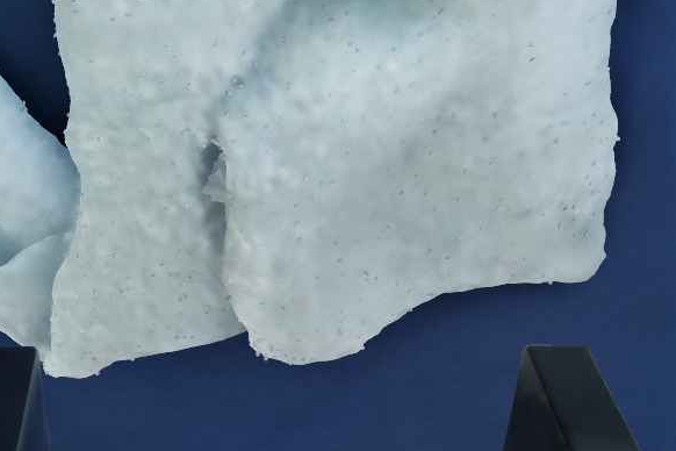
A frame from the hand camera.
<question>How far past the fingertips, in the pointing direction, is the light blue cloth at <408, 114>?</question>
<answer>7.3 centimetres.</answer>
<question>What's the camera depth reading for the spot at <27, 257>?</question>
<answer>22.4 centimetres.</answer>
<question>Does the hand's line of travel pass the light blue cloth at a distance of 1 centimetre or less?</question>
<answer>No.</answer>
